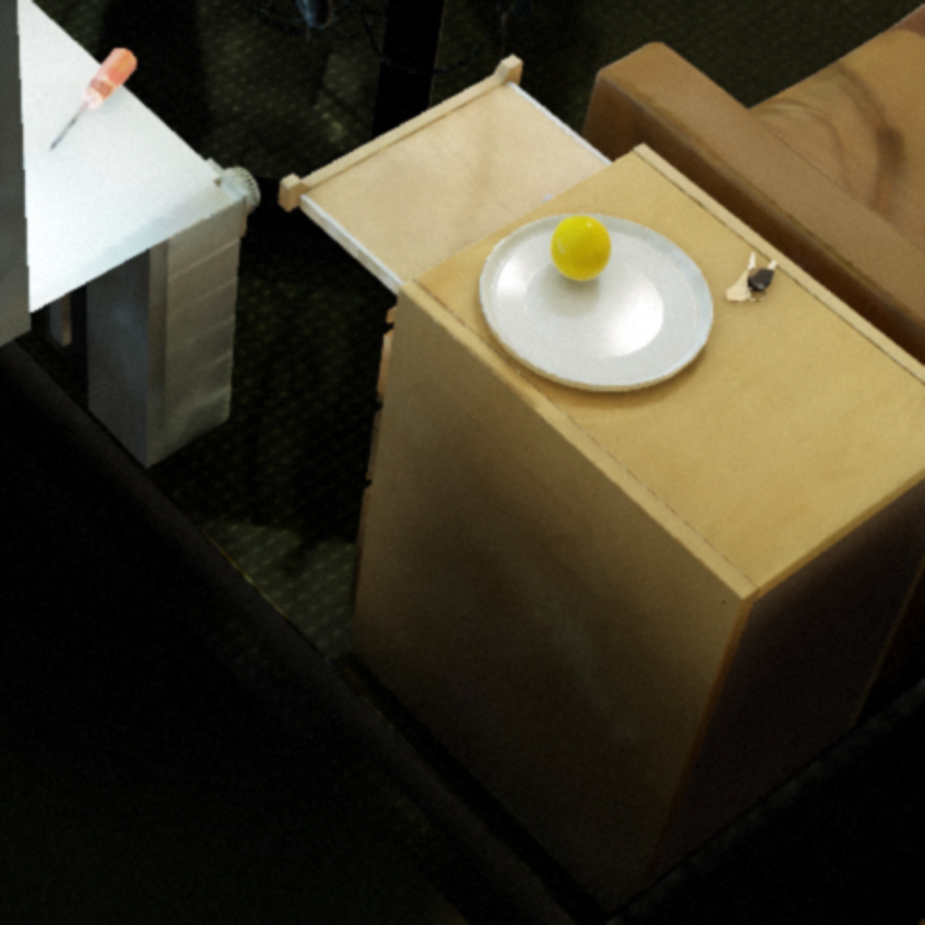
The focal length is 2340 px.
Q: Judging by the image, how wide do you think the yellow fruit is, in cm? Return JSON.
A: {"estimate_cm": 7}
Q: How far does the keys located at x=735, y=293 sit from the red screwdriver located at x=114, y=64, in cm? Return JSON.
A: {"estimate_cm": 78}
